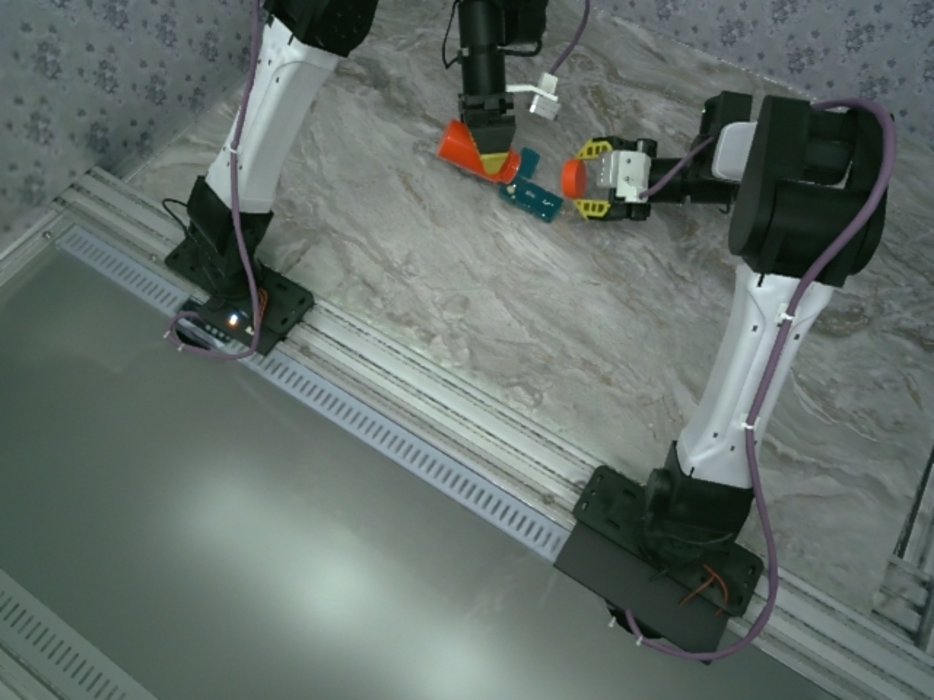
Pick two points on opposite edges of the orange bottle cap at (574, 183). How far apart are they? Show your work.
Actual size ≈ 4.9 cm
Edges: (574, 159), (574, 197)
Apparent size = 197 − 159 = 38 px
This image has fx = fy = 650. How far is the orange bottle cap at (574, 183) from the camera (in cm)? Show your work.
Distance from the camera = focal length × actual size ÷ apparent size = 650 × 4.9 ÷ 38 = 83.8 cm
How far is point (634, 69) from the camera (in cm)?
105.0
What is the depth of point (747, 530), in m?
0.72
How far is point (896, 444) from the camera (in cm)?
77.0
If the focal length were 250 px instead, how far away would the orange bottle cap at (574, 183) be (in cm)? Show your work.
Distance from the camera = focal length × actual size ÷ apparent size = 250 × 4.9 ÷ 38 = 32.2 cm
